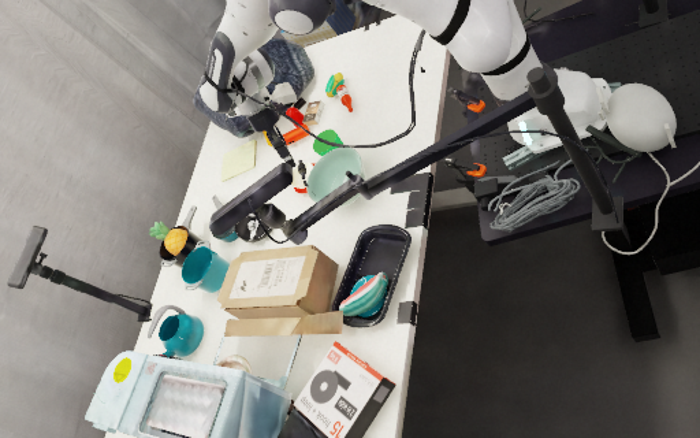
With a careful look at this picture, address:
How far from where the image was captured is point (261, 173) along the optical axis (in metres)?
1.945

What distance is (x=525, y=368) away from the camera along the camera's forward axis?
200.8 cm

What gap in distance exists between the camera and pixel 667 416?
172.8 cm

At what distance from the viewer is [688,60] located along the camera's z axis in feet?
4.290

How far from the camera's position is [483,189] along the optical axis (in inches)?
55.25

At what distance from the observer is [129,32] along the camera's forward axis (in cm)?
234.4

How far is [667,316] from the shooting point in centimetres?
185.1

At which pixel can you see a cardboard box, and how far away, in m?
(270,281), 1.522 m

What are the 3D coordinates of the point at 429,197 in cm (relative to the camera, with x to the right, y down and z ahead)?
(19.4, -5.1, 155.3)

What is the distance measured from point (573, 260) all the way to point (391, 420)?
1056 mm

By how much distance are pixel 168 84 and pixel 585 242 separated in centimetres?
161.7

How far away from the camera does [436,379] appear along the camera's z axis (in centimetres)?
215.8

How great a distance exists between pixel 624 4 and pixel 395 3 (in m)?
0.684

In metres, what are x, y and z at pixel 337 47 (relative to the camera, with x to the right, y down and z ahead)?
(-0.041, -0.548, 2.047)

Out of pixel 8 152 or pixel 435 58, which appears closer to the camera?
pixel 435 58

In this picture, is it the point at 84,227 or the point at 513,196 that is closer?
the point at 513,196

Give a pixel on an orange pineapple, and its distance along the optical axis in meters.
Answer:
[174,237], 1.868 meters

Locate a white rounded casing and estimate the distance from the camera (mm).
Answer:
(641, 117), 1201 mm

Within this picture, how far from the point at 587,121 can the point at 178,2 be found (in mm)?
1926

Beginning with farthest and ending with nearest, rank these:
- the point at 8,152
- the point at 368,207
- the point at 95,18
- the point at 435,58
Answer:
1. the point at 95,18
2. the point at 8,152
3. the point at 435,58
4. the point at 368,207

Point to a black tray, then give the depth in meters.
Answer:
(391, 238), 1.530 meters
